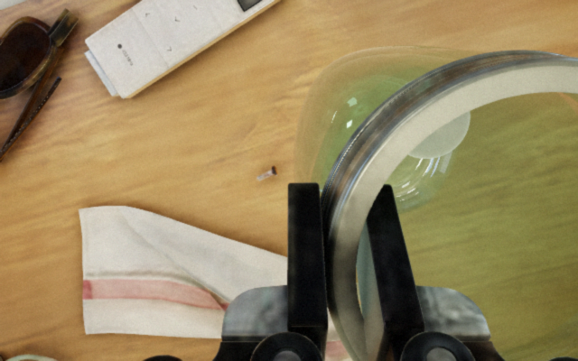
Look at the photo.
how much to nudge the hand left or right for the dark sunglasses at pixel [41, 54]
Give it in centimeters. Round it. Say it as you would aloud.
Left by seventeen centimetres
How far must the end effector move forward until its tips are level with the dark sunglasses at pixel [41, 54]? Give it in centimeters. Round it. Say it as you would aloud.
Nineteen centimetres
Q: how far are the fingertips from the white cloth at pixel [209, 270]? Give it in centimeters. Round it. Say it as you would aloud.
Twenty-one centimetres
